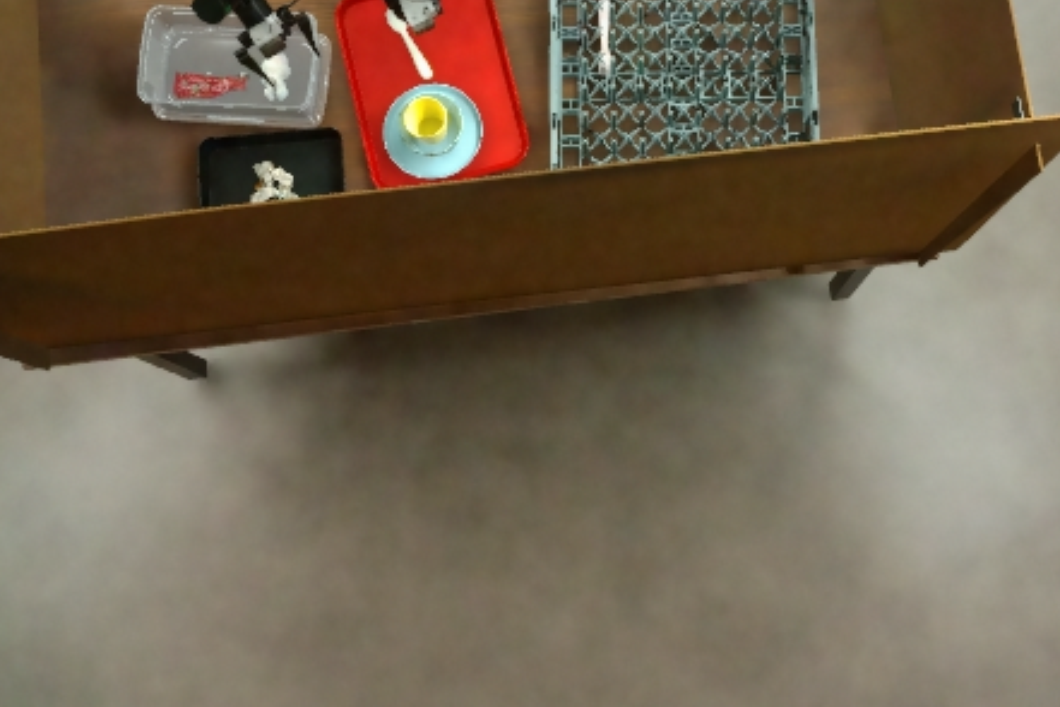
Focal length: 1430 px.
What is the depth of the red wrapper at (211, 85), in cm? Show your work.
True size ≈ 13.4 cm
Opposite edges: (173, 85), (244, 85)
Apparent size = 244 - 173 = 71 px
Depth = focal length × true size / apparent size = 1430 × 13.4 / 71 = 269.9 cm
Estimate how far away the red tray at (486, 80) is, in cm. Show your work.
True size ≈ 30.2 cm
Opposite edges: (353, 100), (509, 62)
Apparent size = √((509 - 353)² + (100 - 62)²) = 161 px
Depth = focal length × true size / apparent size = 1430 × 30.2 / 161 = 268.2 cm
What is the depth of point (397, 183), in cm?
268.7
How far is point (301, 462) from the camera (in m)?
3.342
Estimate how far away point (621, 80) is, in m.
2.719
